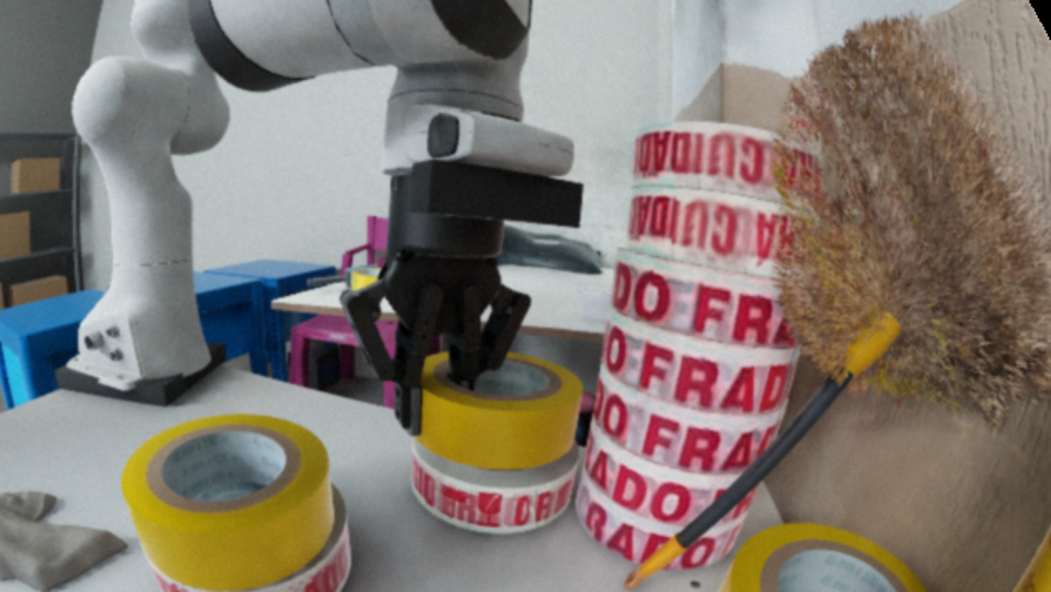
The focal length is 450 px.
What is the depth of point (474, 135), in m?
0.187
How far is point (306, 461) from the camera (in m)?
0.241
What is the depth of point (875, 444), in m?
0.207
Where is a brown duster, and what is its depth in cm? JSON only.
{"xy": [950, 210], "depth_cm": 11.0}
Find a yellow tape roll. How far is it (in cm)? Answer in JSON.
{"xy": [531, 421], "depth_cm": 27.4}
